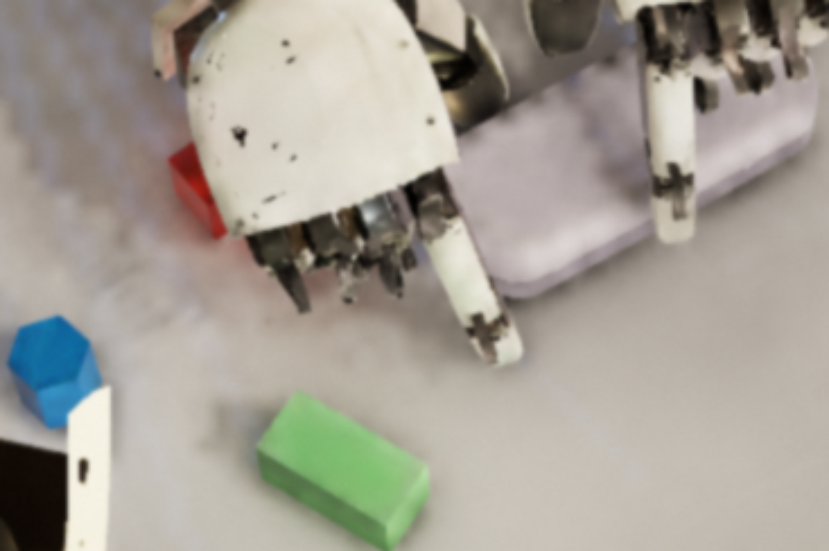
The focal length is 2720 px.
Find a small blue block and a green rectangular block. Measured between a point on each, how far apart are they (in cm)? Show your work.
Small blue block: pixel (59, 387), depth ≈ 104.5 cm
Green rectangular block: pixel (380, 484), depth ≈ 101.4 cm
Offset in the image plane ≈ 12.6 cm
Depth offset = 104.5 − 101.4 = 3.1 cm
Total distance = √(offset in the image plane² + depth offset²) = √(12.6² + 3.1²) = 13.0 cm
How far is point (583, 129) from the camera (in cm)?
107.7
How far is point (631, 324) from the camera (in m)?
1.07
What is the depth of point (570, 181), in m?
1.06
